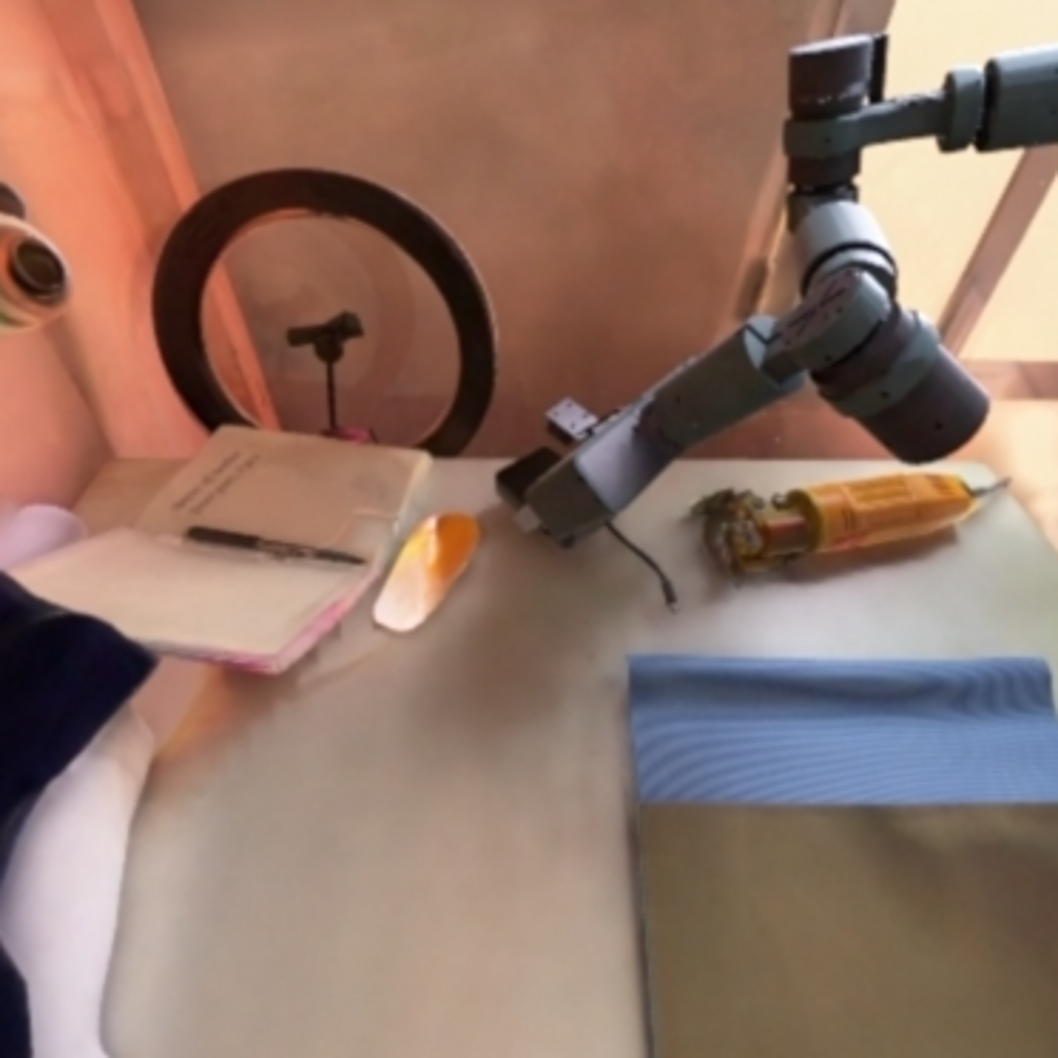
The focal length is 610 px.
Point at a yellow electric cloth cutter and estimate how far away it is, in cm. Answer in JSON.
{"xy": [811, 521], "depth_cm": 50.0}
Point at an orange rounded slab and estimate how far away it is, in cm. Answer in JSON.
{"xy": [402, 604], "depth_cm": 46.7}
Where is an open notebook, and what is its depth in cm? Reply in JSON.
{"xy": [132, 567], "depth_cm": 43.5}
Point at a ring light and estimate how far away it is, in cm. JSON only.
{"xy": [183, 294], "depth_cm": 54.2}
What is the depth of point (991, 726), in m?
0.423
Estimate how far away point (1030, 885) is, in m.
0.350
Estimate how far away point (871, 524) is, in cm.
51.2
